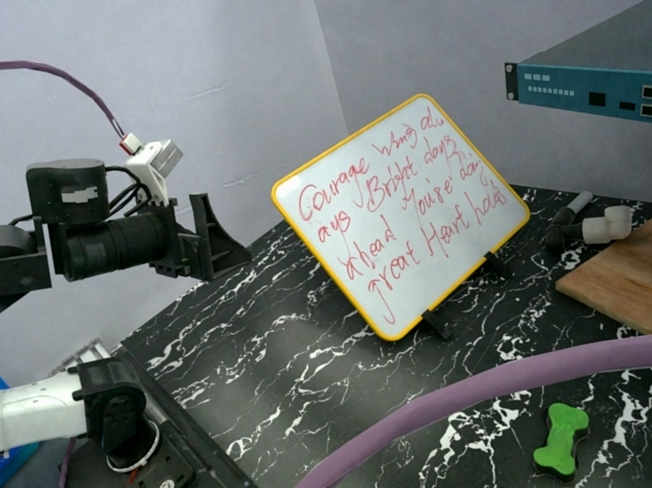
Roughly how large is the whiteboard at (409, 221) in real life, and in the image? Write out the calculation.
Real size ≈ 27.3 cm
Edge pixels: (339, 142), (462, 281)
Size in pixels = √((462 - 339)² + (281 - 142)²) = 186 px
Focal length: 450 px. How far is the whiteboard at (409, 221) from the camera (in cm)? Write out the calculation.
Depth = focal length × real size / size in pixels = 450 × 27.3 / 186 = 66.0 cm
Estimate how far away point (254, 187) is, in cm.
100.9
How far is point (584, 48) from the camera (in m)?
0.464
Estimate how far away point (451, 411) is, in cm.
11.4
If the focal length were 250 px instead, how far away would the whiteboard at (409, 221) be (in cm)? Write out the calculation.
Depth = focal length × real size / size in pixels = 250 × 27.3 / 186 = 36.7 cm
